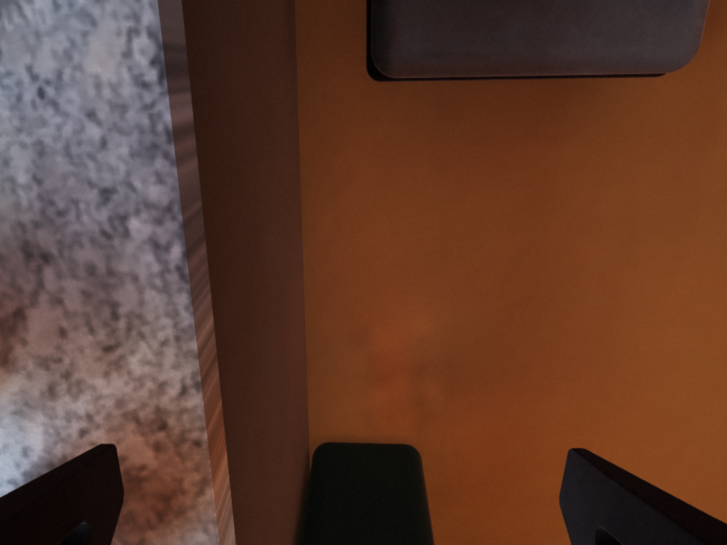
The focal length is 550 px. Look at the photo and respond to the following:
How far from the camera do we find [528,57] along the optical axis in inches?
31.59

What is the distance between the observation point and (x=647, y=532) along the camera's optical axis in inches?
3.30

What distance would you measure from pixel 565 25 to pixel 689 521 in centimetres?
83.7

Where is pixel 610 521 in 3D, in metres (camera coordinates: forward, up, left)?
(0.094, -0.042, -0.041)

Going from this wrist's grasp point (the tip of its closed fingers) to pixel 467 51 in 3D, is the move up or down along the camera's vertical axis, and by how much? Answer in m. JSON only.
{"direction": "up", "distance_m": 0.358}

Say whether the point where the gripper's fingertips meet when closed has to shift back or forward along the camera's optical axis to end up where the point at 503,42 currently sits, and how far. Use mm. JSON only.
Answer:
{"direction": "forward", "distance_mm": 681}

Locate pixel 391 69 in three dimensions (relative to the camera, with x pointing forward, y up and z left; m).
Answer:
(0.815, 0.302, -0.041)

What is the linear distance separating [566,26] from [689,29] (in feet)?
0.550

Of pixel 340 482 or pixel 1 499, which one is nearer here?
pixel 1 499

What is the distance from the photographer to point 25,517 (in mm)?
75

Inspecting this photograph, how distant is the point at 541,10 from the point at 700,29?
0.224 m

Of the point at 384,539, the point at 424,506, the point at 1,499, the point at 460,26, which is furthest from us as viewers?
the point at 424,506

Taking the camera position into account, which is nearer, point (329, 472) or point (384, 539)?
point (384, 539)

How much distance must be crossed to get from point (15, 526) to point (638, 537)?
0.091 m

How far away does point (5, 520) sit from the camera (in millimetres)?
72

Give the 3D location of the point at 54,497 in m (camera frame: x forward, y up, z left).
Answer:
(0.083, -0.035, 0.049)

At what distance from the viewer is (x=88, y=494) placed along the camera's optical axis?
0.307ft

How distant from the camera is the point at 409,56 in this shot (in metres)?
0.799

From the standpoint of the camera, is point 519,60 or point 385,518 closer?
point 519,60

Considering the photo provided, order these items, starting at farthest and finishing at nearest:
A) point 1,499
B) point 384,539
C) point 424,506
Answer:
point 424,506
point 384,539
point 1,499

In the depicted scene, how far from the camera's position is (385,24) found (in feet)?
2.583

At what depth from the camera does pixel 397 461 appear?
1.185 m

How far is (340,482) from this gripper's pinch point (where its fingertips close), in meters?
1.083

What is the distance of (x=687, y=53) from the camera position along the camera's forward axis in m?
0.802

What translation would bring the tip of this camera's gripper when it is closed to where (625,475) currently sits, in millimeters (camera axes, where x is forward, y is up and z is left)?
(-16, 6, -49)

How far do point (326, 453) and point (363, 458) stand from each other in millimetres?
85

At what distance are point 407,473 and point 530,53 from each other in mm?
828
